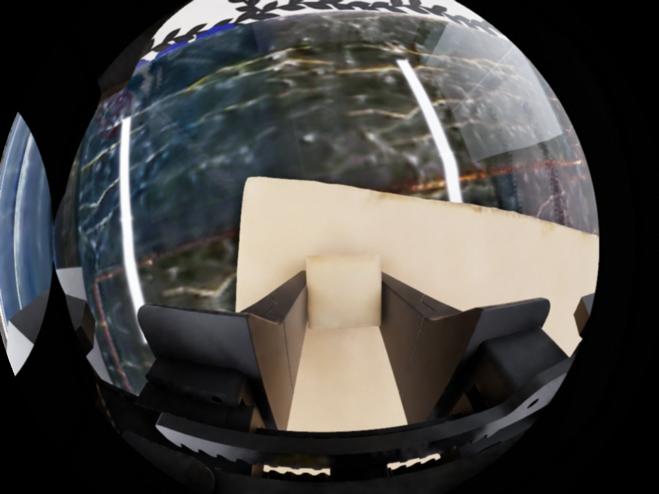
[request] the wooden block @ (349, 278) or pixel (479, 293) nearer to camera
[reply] The wooden block @ (349, 278)
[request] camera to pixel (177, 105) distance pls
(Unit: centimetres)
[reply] About 13.3 cm
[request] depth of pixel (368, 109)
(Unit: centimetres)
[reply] About 14.1 cm
